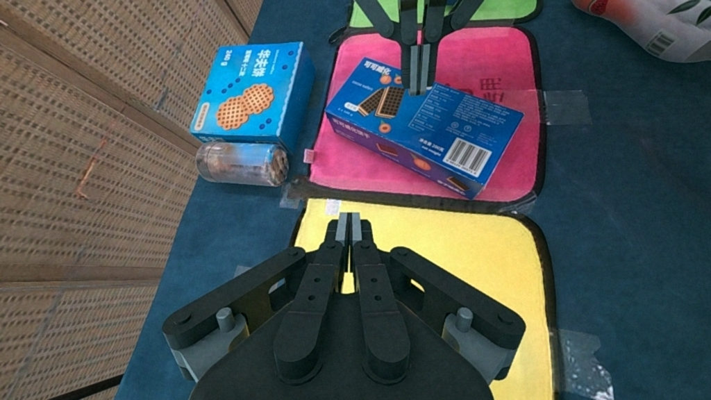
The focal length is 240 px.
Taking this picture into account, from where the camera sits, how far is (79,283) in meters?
0.672

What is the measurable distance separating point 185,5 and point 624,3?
3.344 feet

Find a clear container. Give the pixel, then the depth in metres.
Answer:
[230, 164], 0.316 metres

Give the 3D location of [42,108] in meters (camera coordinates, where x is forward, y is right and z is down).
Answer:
(0.526, -0.679, -0.198)

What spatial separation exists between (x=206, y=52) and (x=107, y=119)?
0.386m

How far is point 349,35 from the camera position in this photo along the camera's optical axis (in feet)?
1.378

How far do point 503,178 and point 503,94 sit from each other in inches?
5.00

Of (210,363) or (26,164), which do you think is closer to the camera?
(210,363)

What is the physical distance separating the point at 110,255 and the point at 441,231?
966 mm

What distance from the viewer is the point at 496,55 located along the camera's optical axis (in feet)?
1.167

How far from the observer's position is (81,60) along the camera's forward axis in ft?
1.828

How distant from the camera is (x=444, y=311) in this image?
97 millimetres

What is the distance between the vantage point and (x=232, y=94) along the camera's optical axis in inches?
14.16

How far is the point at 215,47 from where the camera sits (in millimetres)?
860

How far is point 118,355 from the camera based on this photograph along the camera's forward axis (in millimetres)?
836

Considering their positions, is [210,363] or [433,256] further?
[433,256]

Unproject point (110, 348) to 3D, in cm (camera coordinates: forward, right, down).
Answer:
(80.5, -81.6, 49.5)

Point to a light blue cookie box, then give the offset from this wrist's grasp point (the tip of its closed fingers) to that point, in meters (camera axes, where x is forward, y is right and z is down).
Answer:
(250, 109), offset (0.181, -0.145, -0.148)

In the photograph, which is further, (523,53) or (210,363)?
(523,53)
